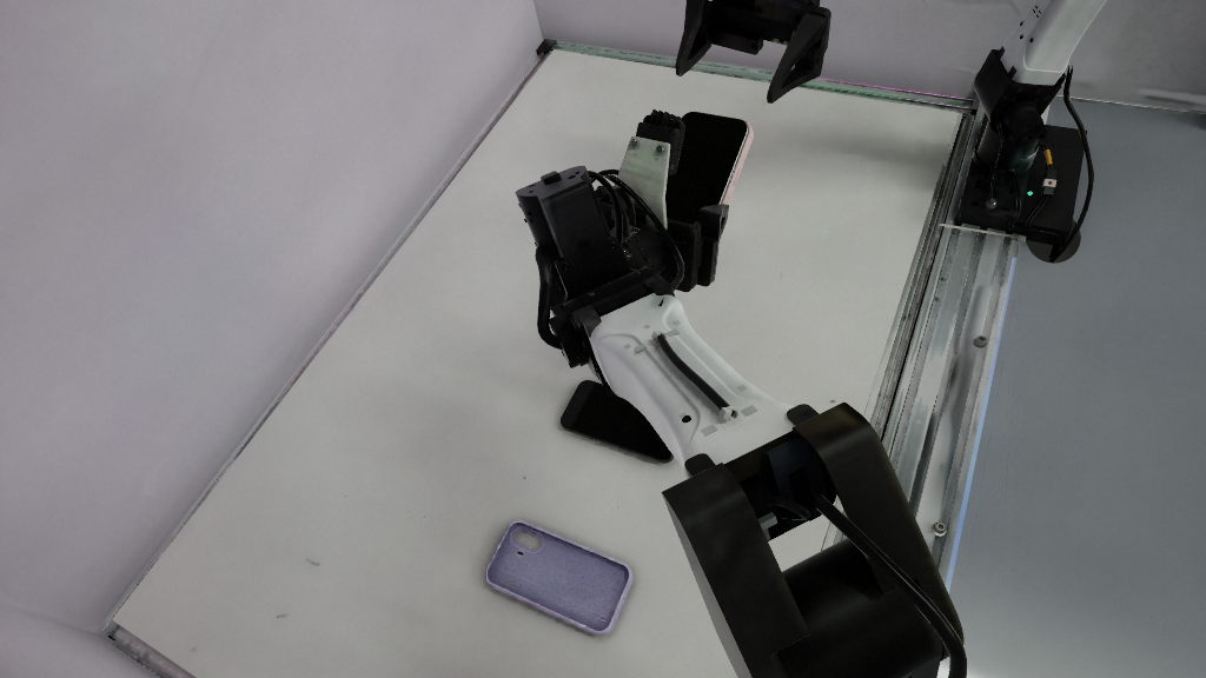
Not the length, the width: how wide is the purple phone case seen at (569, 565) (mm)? 77 mm
